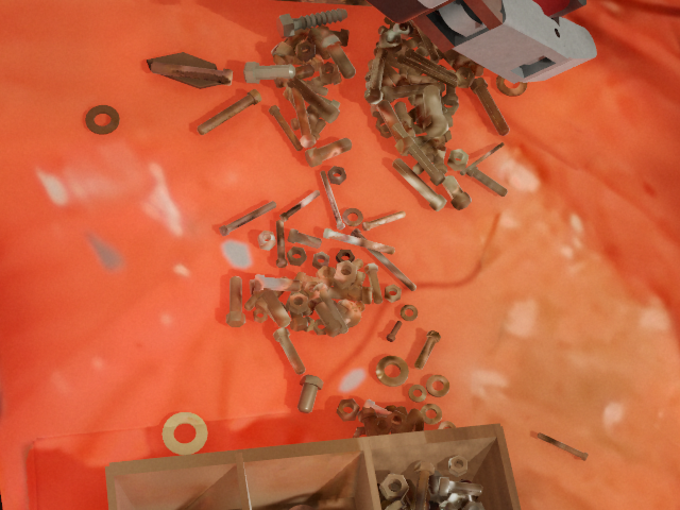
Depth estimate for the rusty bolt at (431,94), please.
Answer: 90.8 centimetres
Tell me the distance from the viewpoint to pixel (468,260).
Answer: 88.1 centimetres
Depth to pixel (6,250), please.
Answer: 86.5 centimetres
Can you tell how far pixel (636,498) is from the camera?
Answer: 81.9 centimetres
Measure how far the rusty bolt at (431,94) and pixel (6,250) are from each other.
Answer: 26.0 centimetres
